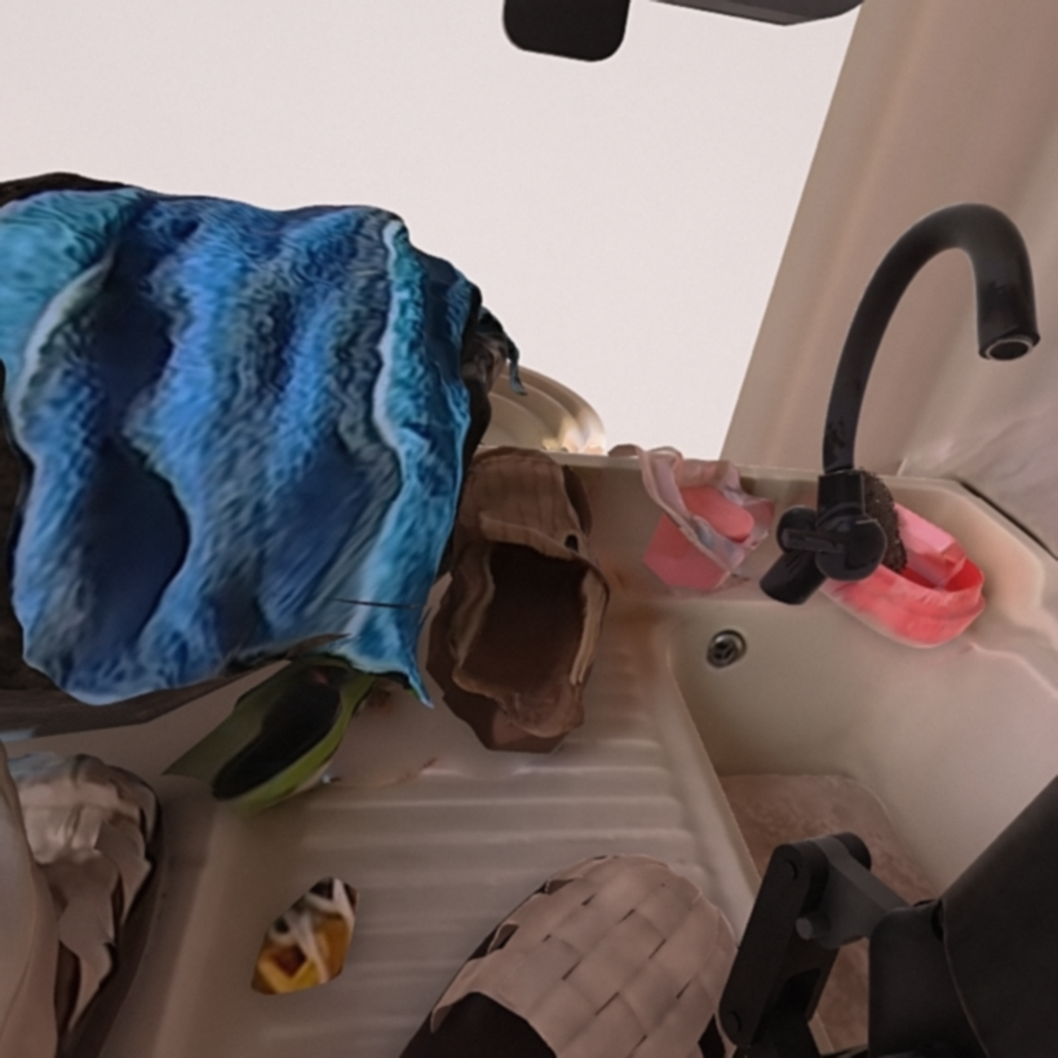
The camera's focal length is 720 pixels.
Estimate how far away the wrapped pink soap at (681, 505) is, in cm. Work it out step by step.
Real size ≈ 12.6 cm
Opposite edges: (620, 444), (740, 564)
Apparent size = √((740 − 620)² + (564 − 444)²) = 170 px
Distance from the camera = focal length × real size / apparent size = 720 × 12.6 / 170 = 53.4 cm
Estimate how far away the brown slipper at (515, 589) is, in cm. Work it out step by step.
Real size ≈ 9.0 cm
Opposite edges: (451, 580), (610, 603)
Apparent size = √((610 − 451)² + (603 − 580)²) = 161 px
Distance from the camera = focal length × real size / apparent size = 720 × 9.0 / 161 = 40.2 cm
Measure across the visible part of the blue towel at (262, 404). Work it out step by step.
Real size ≈ 16.8 cm
Opposite edges: (260, 662), (264, 209)
Apparent size = √((264 − 260)² + (662 − 209)²) = 453 px
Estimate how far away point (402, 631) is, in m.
0.277
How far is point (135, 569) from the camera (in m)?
0.229
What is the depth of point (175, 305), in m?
0.225
